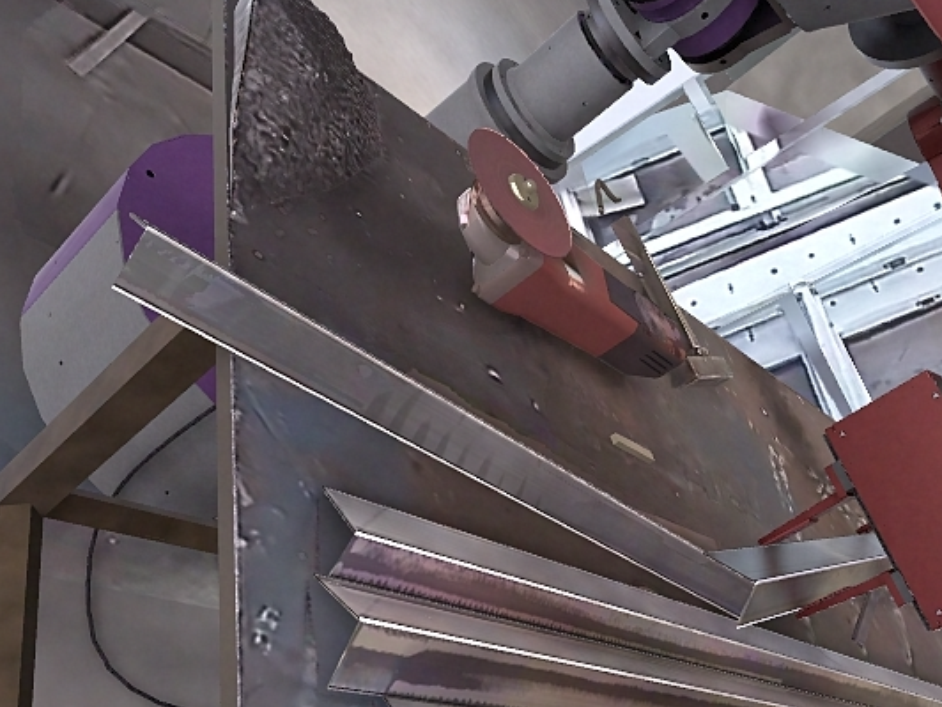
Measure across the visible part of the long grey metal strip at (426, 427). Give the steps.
Actual size ≈ 3.6 cm
Opposite edges: (415, 448), (445, 396)
Size in the image = √((445 − 415)² + (448 − 396)²) = 60 px
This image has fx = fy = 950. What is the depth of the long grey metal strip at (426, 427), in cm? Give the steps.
Depth = focal length × actual size / size in the image = 950 × 3.6 / 60 = 57.0 cm
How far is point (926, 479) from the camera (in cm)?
65.1
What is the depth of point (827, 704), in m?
0.85
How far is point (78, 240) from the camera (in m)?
1.21
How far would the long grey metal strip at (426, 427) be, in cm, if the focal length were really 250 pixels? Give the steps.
Depth = focal length × actual size / size in the image = 250 × 3.6 / 60 = 15.0 cm
